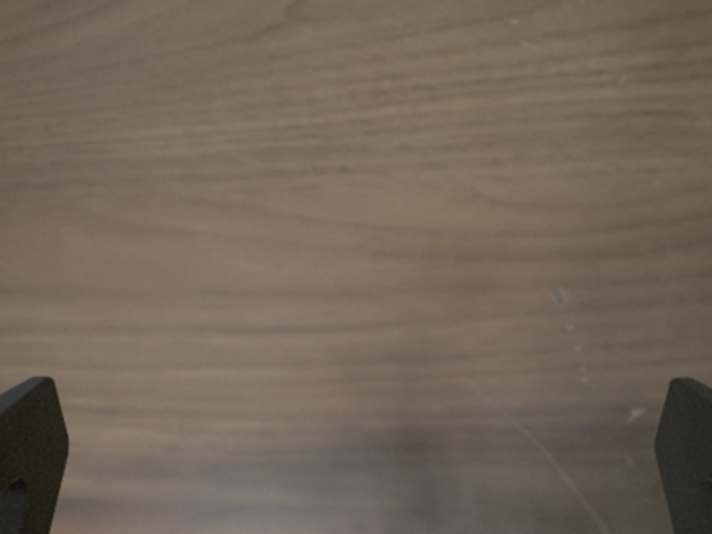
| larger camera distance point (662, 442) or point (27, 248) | point (27, 248) |
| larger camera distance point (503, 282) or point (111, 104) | point (111, 104) |
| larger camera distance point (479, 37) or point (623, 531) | point (479, 37) |
